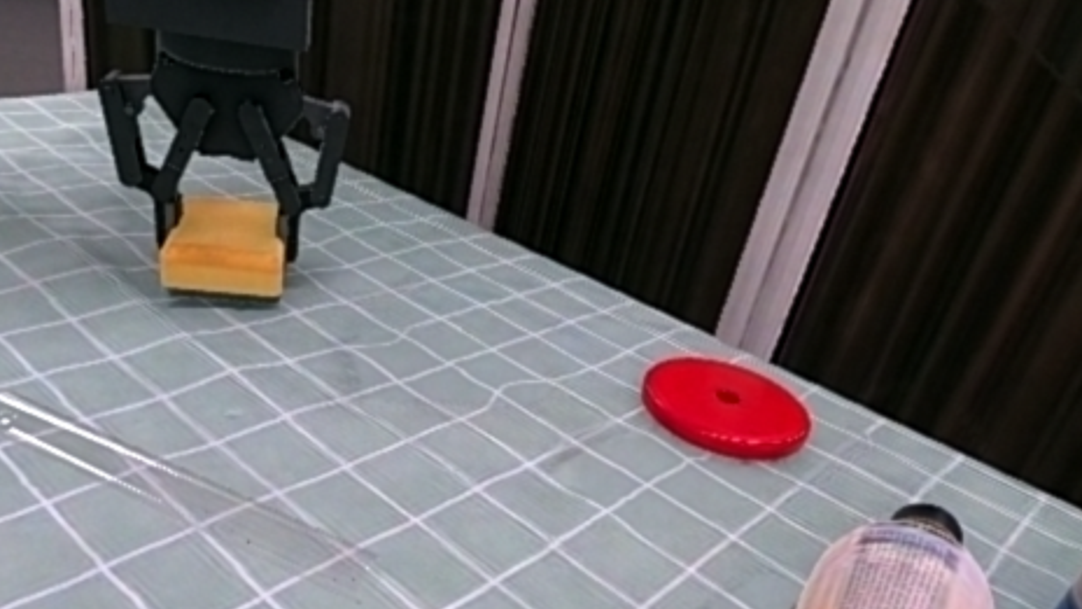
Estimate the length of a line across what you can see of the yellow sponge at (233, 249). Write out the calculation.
Real size ≈ 6.5 cm
Endpoints: (166, 244), (282, 254)
Size in the image = √((282 - 166)² + (254 - 244)²) = 116 px
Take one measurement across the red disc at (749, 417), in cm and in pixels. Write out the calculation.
Real size ≈ 9.5 cm
Endpoints: (643, 381), (809, 437)
Size in the image = √((809 - 643)² + (437 - 381)²) = 175 px
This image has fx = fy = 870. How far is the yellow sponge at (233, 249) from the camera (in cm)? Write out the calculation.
Distance = focal length × real size / size in the image = 870 × 6.5 / 116 = 48.8 cm
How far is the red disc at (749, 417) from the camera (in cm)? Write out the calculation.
Distance = focal length × real size / size in the image = 870 × 9.5 / 175 = 47.2 cm
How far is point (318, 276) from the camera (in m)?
0.575
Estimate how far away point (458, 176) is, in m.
1.127
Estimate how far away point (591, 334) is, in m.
0.570
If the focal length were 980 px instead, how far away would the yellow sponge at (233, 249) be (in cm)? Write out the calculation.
Distance = focal length × real size / size in the image = 980 × 6.5 / 116 = 54.9 cm
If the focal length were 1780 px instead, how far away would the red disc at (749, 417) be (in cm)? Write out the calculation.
Distance = focal length × real size / size in the image = 1780 × 9.5 / 175 = 96.6 cm
